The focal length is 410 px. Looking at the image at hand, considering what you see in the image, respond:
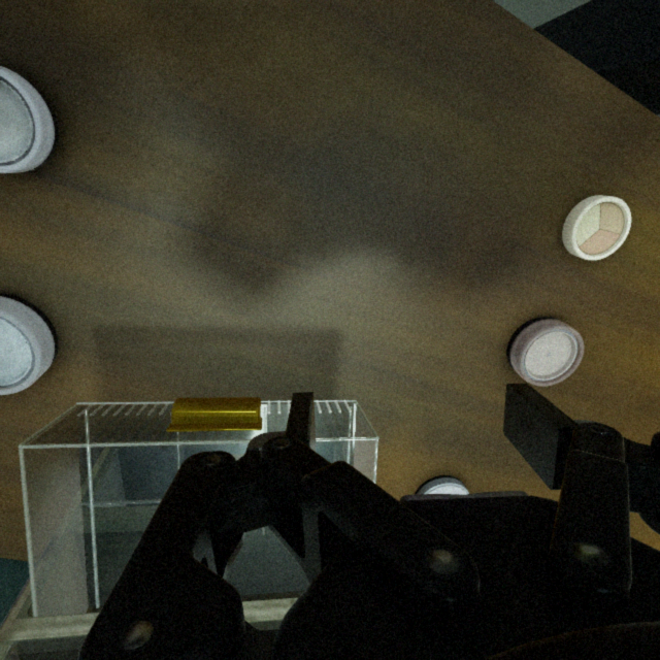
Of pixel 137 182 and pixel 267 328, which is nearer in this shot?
pixel 137 182

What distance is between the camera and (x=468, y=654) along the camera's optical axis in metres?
0.061

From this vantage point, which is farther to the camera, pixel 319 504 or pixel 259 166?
pixel 259 166

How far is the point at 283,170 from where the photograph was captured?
285 millimetres

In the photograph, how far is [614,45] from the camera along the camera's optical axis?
496 millimetres

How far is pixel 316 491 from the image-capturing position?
0.091 meters

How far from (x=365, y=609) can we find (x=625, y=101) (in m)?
0.374

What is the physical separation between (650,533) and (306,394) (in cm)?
57.2

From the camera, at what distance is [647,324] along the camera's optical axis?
375 millimetres

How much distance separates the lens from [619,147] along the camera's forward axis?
0.308 meters

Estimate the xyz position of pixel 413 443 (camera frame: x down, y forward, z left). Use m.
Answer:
(0.111, 0.396, -0.081)

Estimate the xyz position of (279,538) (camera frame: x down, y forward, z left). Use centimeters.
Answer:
(5.8, 11.4, 1.4)

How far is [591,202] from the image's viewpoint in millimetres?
309

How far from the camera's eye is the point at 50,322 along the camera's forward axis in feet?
0.997

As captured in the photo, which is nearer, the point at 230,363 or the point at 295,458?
the point at 295,458

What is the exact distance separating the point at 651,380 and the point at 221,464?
45.4 cm

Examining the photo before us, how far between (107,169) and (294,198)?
0.410 ft
